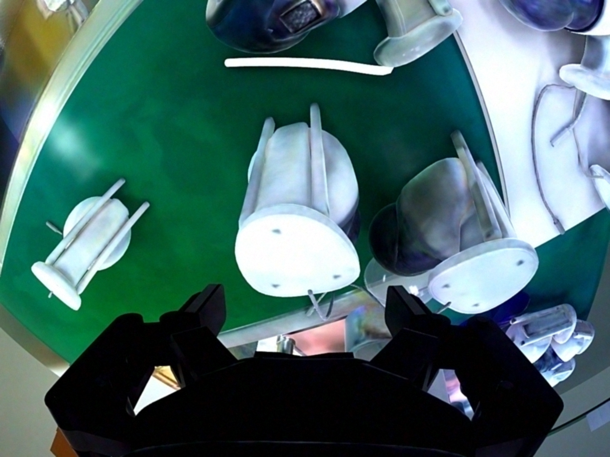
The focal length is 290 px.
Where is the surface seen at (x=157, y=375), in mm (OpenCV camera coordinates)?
(-573, 573, 911)

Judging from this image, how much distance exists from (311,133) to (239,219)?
0.289ft

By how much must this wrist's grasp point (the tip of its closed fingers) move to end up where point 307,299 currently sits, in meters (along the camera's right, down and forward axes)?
(0.003, 0.064, 0.251)

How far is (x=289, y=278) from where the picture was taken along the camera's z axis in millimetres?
175

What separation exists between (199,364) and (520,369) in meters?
0.09

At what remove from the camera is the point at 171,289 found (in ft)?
1.36

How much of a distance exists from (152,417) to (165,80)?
0.28 meters

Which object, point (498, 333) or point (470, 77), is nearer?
point (498, 333)

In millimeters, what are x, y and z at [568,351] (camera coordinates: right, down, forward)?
(527, 245, 362)

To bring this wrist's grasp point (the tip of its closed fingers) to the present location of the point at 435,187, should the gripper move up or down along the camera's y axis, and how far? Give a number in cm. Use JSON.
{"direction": "up", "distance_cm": 7.0}

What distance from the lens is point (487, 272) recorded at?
0.16 meters

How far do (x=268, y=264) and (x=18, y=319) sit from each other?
49.69 inches

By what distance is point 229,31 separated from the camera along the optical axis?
0.14 meters

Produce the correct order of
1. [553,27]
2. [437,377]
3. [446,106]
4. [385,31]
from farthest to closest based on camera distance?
[437,377] → [446,106] → [385,31] → [553,27]

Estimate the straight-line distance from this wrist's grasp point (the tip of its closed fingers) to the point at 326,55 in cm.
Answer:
19.9

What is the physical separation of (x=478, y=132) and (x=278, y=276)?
239mm

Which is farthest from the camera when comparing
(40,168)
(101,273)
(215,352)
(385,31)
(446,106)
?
(101,273)

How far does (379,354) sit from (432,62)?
0.25m

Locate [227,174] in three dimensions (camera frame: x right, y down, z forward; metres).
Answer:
(-0.082, -0.057, 0.292)

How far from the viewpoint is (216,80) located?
23.3cm

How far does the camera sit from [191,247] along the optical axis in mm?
358

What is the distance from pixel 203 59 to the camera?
221 mm

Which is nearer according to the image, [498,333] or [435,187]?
[498,333]

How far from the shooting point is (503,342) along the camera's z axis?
0.249ft

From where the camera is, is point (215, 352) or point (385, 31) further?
point (385, 31)

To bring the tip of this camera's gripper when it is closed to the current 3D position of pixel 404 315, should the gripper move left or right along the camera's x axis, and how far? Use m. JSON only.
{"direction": "right", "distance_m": 0.042}

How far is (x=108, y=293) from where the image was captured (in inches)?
17.66
